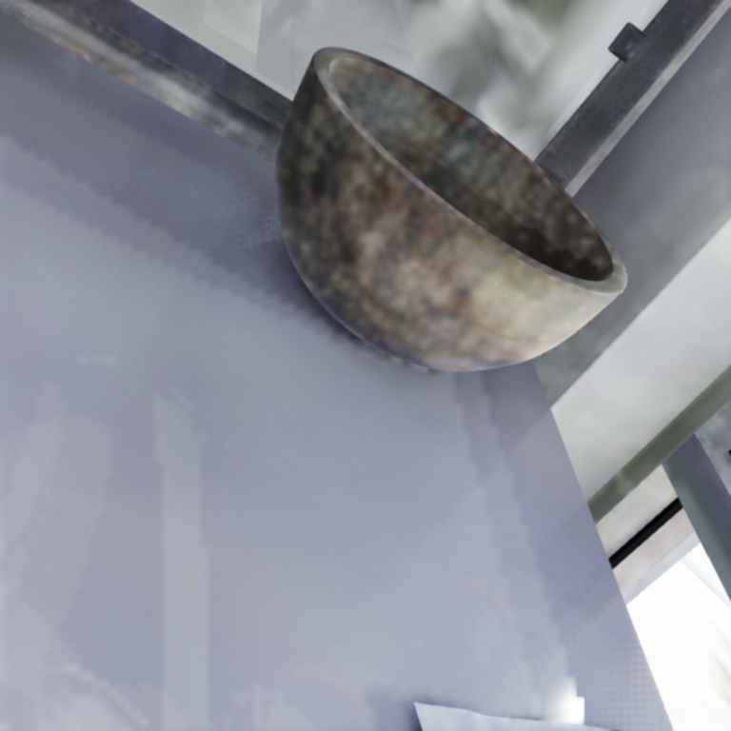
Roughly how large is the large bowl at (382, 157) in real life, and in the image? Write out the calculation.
True size ~ 26.7 cm
Opposite edges: (283, 126), (566, 338)
Size in pixels = sqrt((566 - 283)**2 + (338 - 126)**2) = 354 px
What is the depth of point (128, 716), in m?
0.352
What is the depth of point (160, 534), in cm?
43.3
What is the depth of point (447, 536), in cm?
57.3
